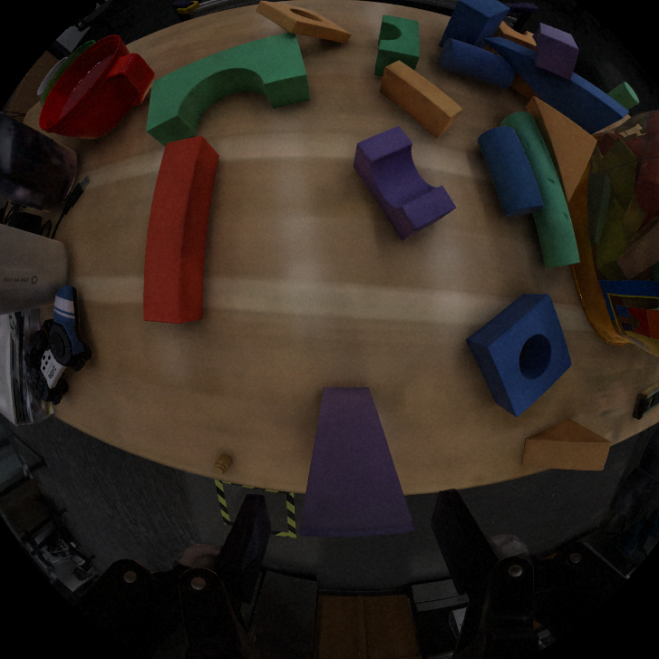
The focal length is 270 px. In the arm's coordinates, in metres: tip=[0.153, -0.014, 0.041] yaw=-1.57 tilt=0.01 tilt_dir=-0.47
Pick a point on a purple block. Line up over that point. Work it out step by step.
Purple block: at (340, 470)
Where the gripper would land: (343, 392)
Offset right in the picture ≈ -0.004 m
Offset up in the picture ≈ 0.005 m, ignoring height (the point only appears below the landing spot because of the viewpoint)
Picture right, in the arm's axes = (cos(yaw), sin(yaw)) = (cos(-1.57), sin(-1.57)) = (0.001, -1.000)
Picture up, in the arm's axes = (-sin(yaw), cos(yaw)) = (1.000, 0.001)
Move = offset right × picture right + offset up × picture up = -0.004 × (0.001, -1.000) + 0.005 × (1.000, 0.001) = (0.005, 0.004) m
New position = tip + move = (0.153, -0.014) + (0.005, 0.004) = (0.158, -0.010) m
Length of the move = √(0.005² + 0.004²) = 0.006 m
Lined up already (within 0.02 m)? 0.006 < 0.02, so yes
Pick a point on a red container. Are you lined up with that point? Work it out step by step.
Red container: at (110, 111)
Where the gripper would land: (343, 392)
Offset right in the picture ≈ -0.259 m
Offset up in the picture ≈ 0.292 m
Picture right, in the arm's axes = (cos(yaw), sin(yaw)) = (cos(-1.57), sin(-1.57)) = (0.001, -1.000)
Picture up, in the arm's axes = (-sin(yaw), cos(yaw)) = (1.000, 0.001)
Move = offset right × picture right + offset up × picture up = -0.259 × (0.001, -1.000) + 0.292 × (1.000, 0.001) = (0.292, 0.259) m
New position = tip + move = (0.153, -0.014) + (0.292, 0.259) = (0.445, 0.245) m
Length of the move = √(0.292² + 0.259²) = 0.390 m
Lined up (within 0.02 m)? 0.390 ≥ 0.02, so no
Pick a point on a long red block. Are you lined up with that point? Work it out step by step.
Long red block: at (185, 254)
Where the gripper would land: (343, 392)
Offset right in the picture ≈ -0.117 m
Offset up in the picture ≈ 0.111 m
Picture right, in the arm's axes = (cos(yaw), sin(yaw)) = (cos(-1.57), sin(-1.57)) = (0.001, -1.000)
Picture up, in the arm's axes = (-sin(yaw), cos(yaw)) = (1.000, 0.001)
Move = offset right × picture right + offset up × picture up = -0.117 × (0.001, -1.000) + 0.111 × (1.000, 0.001) = (0.111, 0.117) m
New position = tip + move = (0.153, -0.014) + (0.111, 0.117) = (0.264, 0.103) m
Length of the move = √(0.111² + 0.117²) = 0.161 m
Lined up (within 0.02 m)? 0.161 ≥ 0.02, so no
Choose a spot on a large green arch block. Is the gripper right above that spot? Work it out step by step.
Large green arch block: at (193, 97)
Where the gripper would land: (343, 392)
Offset right in the picture ≈ -0.138 m
Offset up in the picture ≈ 0.267 m
Picture right, in the arm's axes = (cos(yaw), sin(yaw)) = (cos(-1.57), sin(-1.57)) = (0.001, -1.000)
Picture up, in the arm's axes = (-sin(yaw), cos(yaw)) = (1.000, 0.001)
Move = offset right × picture right + offset up × picture up = -0.138 × (0.001, -1.000) + 0.267 × (1.000, 0.001) = (0.267, 0.138) m
New position = tip + move = (0.153, -0.014) + (0.267, 0.138) = (0.420, 0.124) m
Length of the move = √(0.267² + 0.138²) = 0.301 m
Lined up (within 0.02 m)? 0.301 ≥ 0.02, so no
